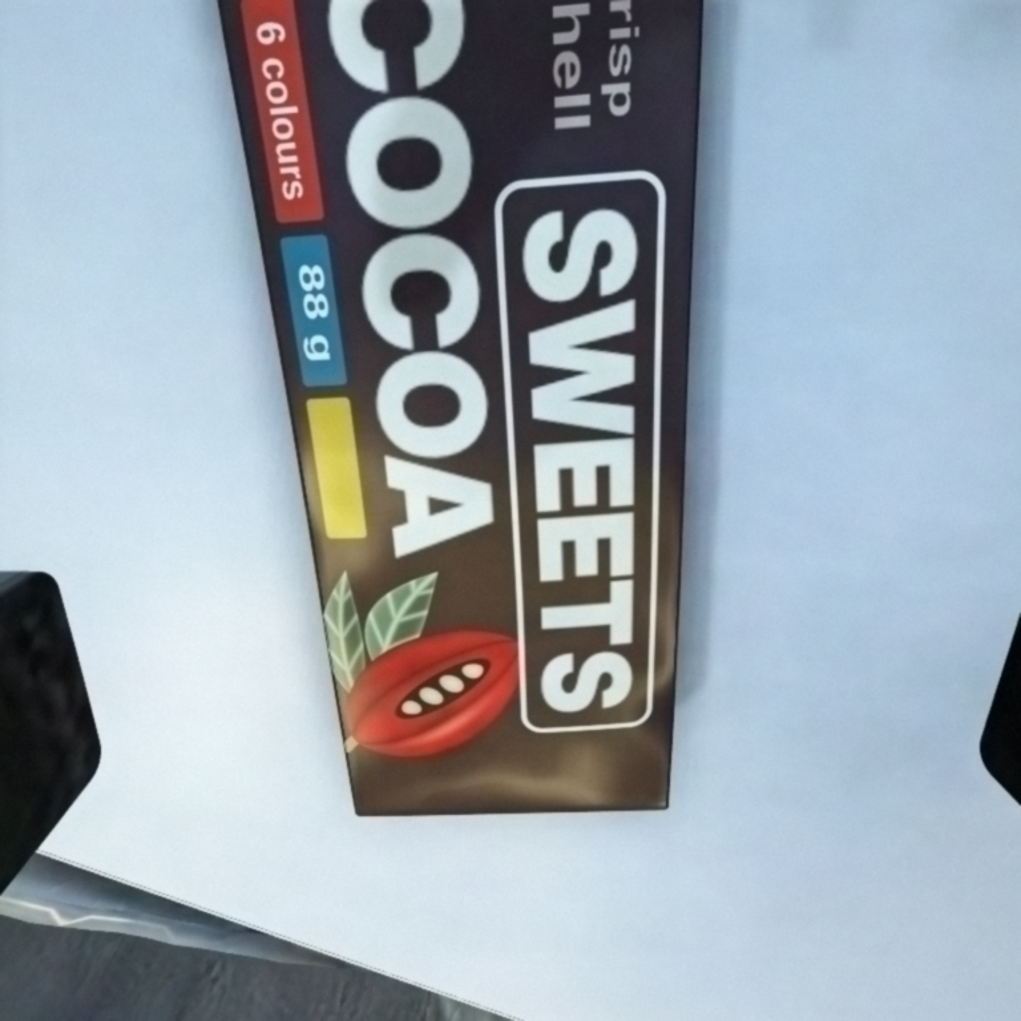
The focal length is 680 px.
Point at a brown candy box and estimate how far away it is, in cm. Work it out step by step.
Pixel: (493, 387)
Endpoints: (288, 408), (687, 408)
Apparent span = 687 - 288 = 399 px
Real span ≈ 6.3 cm
Distance from the camera = focal length * real span / apparent span = 680 * 6.3 / 399 = 10.7 cm
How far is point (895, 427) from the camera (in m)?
0.13
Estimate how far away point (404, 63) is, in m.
0.09
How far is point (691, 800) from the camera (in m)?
0.16
